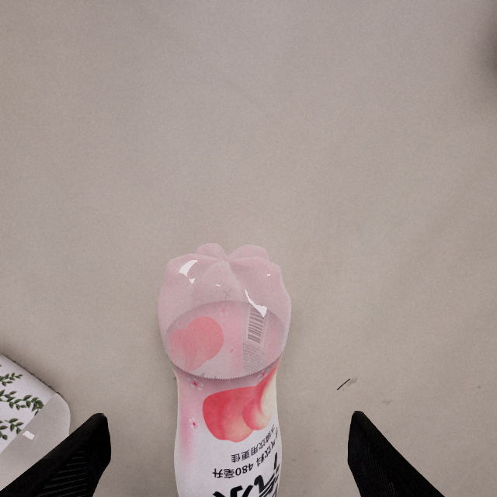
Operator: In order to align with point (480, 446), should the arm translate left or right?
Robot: Right.
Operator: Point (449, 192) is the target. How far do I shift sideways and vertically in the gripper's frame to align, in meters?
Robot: Right: 0.114 meters, up: 0.103 meters.
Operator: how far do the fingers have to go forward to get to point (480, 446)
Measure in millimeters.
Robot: 67 millimeters.
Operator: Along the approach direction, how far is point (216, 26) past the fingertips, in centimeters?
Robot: 4.5 centimeters.
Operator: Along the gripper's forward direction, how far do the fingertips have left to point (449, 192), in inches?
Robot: 1.8 inches.
